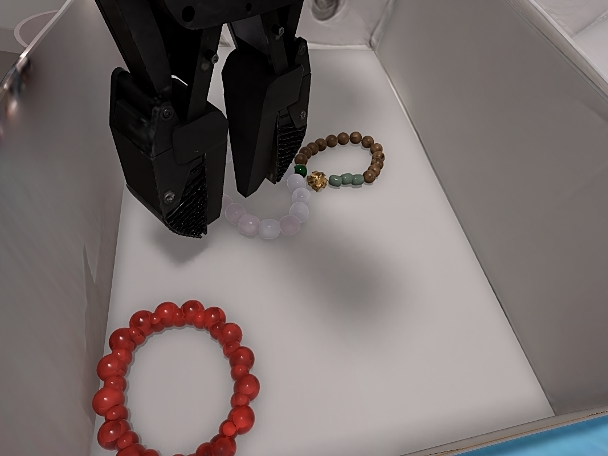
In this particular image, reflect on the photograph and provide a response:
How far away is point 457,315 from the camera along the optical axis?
0.222 metres

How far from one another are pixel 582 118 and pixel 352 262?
0.141 meters

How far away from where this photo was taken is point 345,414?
182 mm

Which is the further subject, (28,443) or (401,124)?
(401,124)

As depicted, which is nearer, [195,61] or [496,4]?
[195,61]

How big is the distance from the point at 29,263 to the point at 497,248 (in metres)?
0.235

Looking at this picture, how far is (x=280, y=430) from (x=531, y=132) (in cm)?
20.7

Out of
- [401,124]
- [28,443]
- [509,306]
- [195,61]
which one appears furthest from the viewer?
[401,124]

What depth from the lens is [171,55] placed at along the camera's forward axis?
0.443 feet

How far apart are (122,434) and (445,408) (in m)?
0.150

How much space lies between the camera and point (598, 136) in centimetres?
17.9

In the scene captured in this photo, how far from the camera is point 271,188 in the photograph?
0.255 metres

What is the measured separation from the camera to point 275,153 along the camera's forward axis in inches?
8.31

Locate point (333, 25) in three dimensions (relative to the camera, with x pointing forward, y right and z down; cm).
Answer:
(34.7, 2.7, -18.5)

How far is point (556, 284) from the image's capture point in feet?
0.646

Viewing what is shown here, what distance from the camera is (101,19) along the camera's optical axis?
19.9 cm

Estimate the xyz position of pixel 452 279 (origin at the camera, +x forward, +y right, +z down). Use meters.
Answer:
(0.237, 0.094, 0.032)
